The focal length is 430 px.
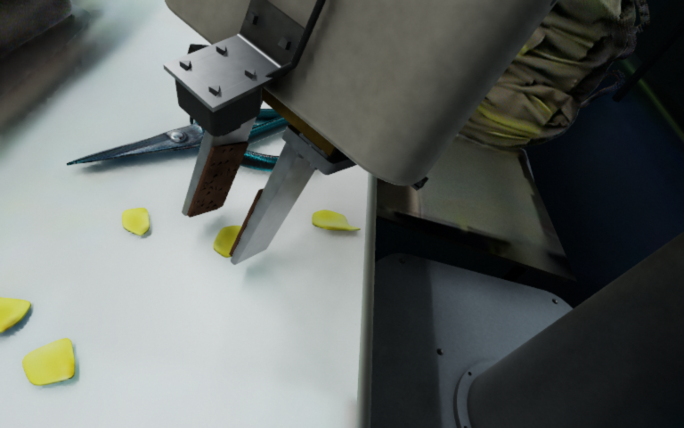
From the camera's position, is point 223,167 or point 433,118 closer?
point 433,118

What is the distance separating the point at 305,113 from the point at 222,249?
0.11 metres

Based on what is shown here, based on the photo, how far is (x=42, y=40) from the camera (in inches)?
12.45

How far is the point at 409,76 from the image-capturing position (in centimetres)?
14.1

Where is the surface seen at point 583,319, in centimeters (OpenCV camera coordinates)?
(27.6, 12.0, 48.6)

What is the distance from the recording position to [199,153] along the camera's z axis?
21.8 centimetres

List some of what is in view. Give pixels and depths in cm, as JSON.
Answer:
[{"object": "green handled scissors", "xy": [191, 139], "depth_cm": 28.6}, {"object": "small yellow scrap", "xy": [337, 220], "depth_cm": 28.9}, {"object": "heaped bags", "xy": [582, 78], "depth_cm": 89.3}]

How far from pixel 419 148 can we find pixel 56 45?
309 mm

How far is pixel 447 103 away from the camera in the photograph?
14.4 centimetres

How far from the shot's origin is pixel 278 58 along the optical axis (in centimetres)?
16.3

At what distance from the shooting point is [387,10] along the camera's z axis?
13.9cm

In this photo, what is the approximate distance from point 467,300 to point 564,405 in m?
0.32

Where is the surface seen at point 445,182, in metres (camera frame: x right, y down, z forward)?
(0.220, -0.067, 0.903)

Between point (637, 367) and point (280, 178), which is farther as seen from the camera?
point (637, 367)

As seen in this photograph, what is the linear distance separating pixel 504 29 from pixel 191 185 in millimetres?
168

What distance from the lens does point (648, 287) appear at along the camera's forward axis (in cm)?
41.6

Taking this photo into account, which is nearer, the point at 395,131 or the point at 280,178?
the point at 395,131

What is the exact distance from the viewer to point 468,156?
99.7cm
